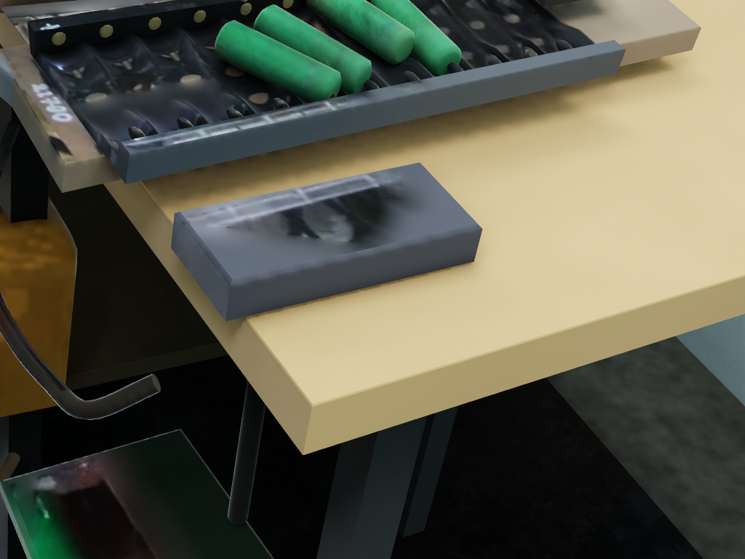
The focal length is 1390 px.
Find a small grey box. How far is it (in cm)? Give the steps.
Position in the image: (420, 230)
Edges: (187, 269), (466, 211)
Size in pixels = √((466 − 187)² + (269 − 211)²) = 285 px
True size ≈ 13.2 cm
Distance from the camera = focal length × true size ÷ size in pixels = 1390 × 13.2 ÷ 285 = 64.4 cm
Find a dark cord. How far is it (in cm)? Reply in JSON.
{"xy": [49, 375], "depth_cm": 62.1}
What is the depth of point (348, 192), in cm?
63.7
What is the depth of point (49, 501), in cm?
72.0
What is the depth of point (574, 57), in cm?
73.2
